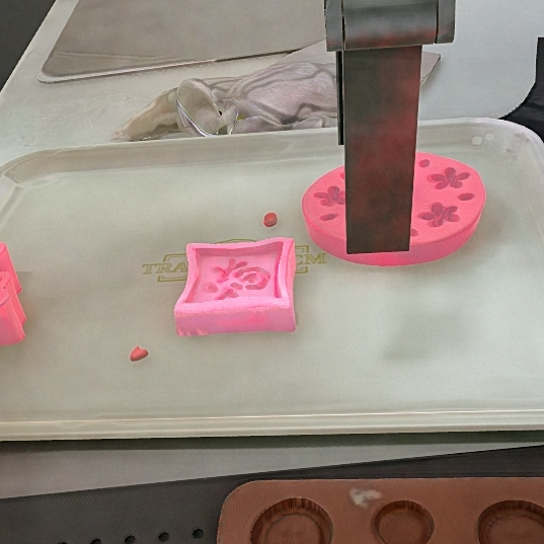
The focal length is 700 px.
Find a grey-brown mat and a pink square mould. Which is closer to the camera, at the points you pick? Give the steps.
Grey-brown mat: at (119, 17), depth ≈ 79.5 cm
Pink square mould: at (239, 283), depth ≈ 36.4 cm
Compare the depths: 36.4 < 79.5
Answer: pink square mould
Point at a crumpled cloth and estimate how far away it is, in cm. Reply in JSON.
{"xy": [275, 98], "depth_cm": 50.1}
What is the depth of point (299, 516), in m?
0.263
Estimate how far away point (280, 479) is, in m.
0.279
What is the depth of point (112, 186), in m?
0.485
